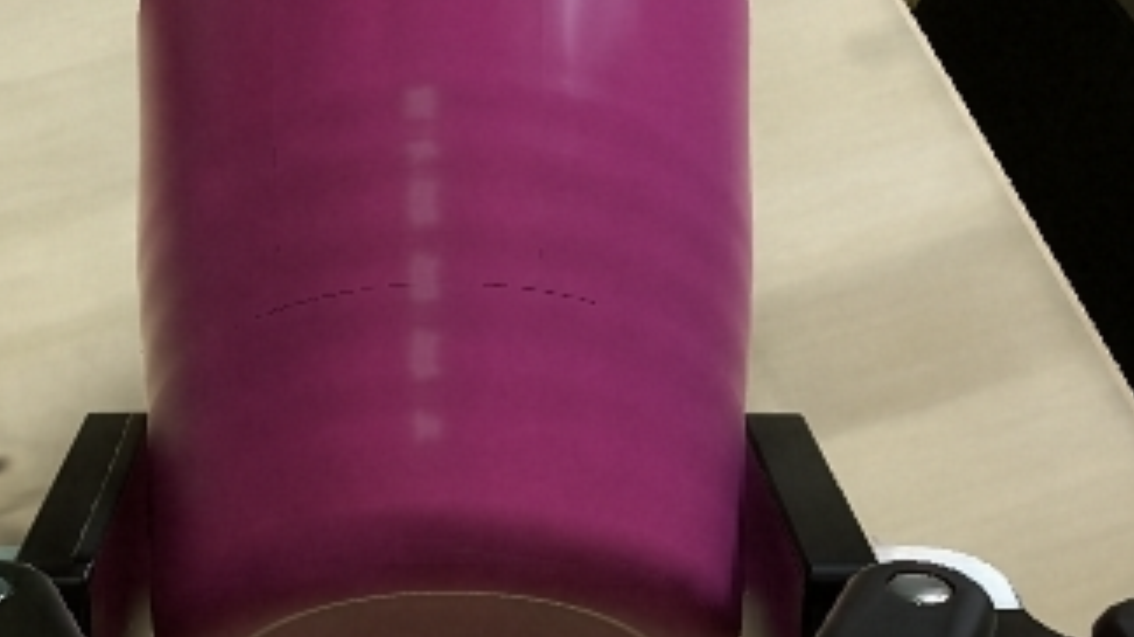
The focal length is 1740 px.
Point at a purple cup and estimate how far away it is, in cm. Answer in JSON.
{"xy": [362, 295], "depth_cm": 15.8}
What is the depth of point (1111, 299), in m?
0.816
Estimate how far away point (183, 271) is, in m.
0.173
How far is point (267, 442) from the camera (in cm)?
15.5
